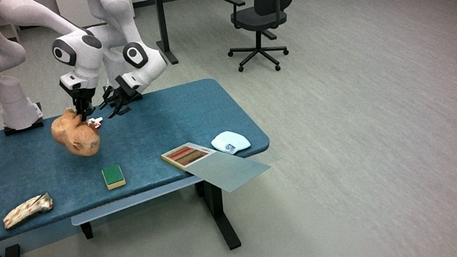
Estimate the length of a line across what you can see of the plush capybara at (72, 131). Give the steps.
Actual size ≈ 21.0 cm
Endpoints: (54, 119), (98, 148)
Size in the image = √((98 - 54)² + (148 - 119)²) = 53 px
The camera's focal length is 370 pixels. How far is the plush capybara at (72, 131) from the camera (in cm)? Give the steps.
Depth = focal length · actual size / size in the image = 370 · 21.0 / 53 = 146.6 cm
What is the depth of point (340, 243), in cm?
208.9
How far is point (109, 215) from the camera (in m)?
2.328
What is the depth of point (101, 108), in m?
1.576
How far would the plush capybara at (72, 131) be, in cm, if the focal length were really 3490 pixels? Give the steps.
Depth = focal length · actual size / size in the image = 3490 · 21.0 / 53 = 1382.8 cm
